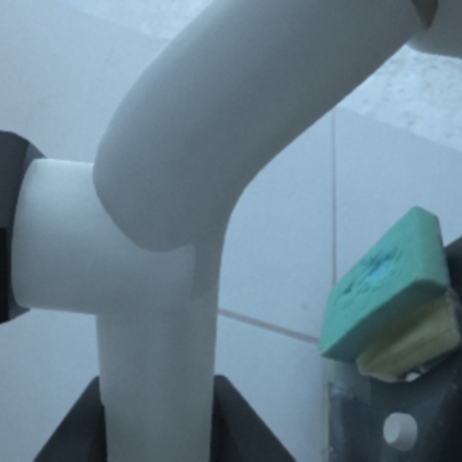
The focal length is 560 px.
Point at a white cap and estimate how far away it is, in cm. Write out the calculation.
Location: (406, 433)
Opposite edges: (400, 413), (400, 450)
Size in the image = 450 - 413 = 37 px
True size ≈ 2.5 cm
Distance from the camera = focal length × true size / size in the image = 560 × 2.5 / 37 = 37.8 cm
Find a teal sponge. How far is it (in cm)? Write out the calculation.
Location: (372, 303)
Opposite edges: (322, 356), (442, 235)
Size in the image = √((442 - 322)² + (356 - 235)²) = 170 px
True size ≈ 12.3 cm
Distance from the camera = focal length × true size / size in the image = 560 × 12.3 / 170 = 40.5 cm
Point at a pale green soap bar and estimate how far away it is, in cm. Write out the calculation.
Location: (445, 329)
Opposite edges: (403, 327), (434, 365)
Size in the image = √((434 - 403)² + (365 - 327)²) = 49 px
True size ≈ 3.3 cm
Distance from the camera = focal length × true size / size in the image = 560 × 3.3 / 49 = 37.7 cm
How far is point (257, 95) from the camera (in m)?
0.061
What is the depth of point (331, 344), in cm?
42.0
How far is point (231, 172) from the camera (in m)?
0.066
